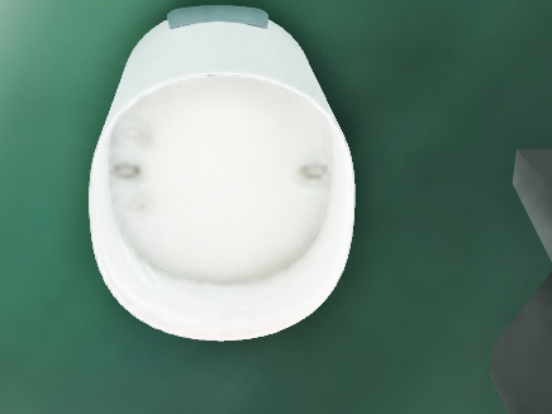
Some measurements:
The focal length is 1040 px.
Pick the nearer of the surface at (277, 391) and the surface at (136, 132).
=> surface at (136, 132)
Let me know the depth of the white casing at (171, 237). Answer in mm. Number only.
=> 121
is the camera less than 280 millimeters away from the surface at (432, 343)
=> Yes
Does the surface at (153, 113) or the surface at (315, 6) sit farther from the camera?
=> surface at (315, 6)
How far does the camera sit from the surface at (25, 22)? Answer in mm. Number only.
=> 134
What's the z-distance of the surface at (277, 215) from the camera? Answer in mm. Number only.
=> 121
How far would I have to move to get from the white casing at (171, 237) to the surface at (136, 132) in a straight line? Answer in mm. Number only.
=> 13
